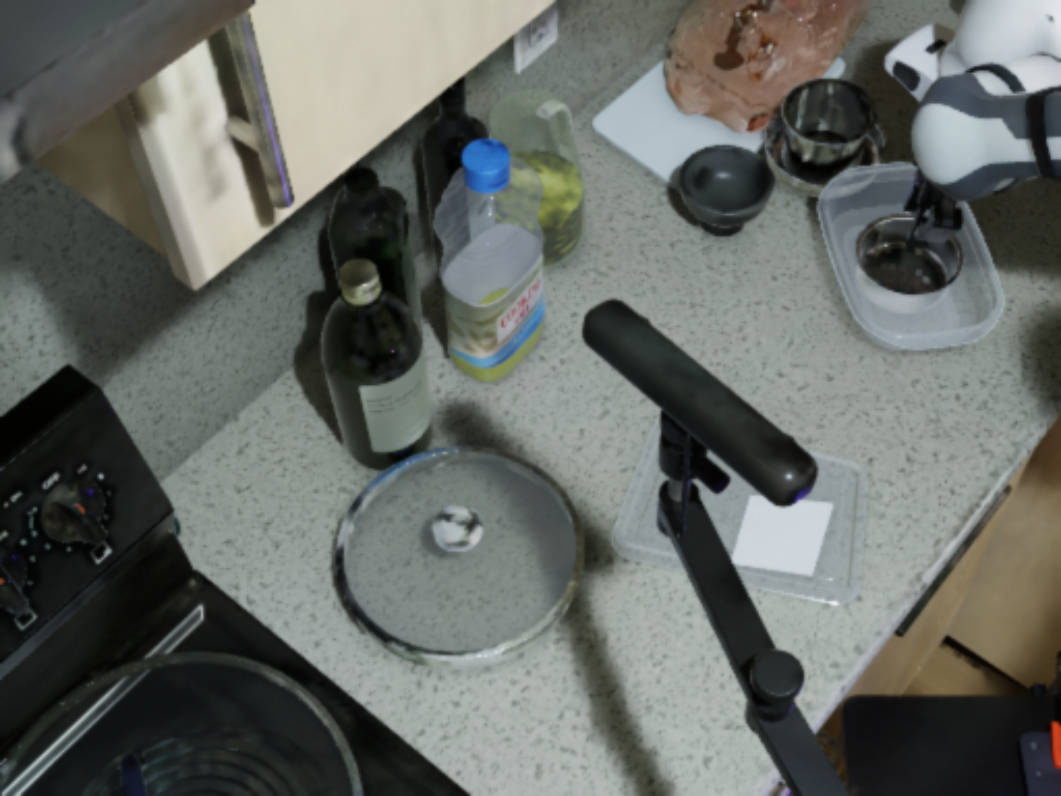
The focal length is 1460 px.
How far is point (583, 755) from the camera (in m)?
1.244
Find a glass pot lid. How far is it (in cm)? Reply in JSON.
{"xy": [434, 575], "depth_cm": 129.8}
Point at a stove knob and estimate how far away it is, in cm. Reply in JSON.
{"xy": [73, 513], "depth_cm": 105.6}
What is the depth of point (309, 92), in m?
0.766
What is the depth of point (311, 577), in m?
1.347
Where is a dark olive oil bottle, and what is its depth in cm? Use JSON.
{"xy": [367, 316], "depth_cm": 124.8}
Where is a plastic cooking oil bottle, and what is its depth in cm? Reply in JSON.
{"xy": [498, 280], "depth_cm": 133.9}
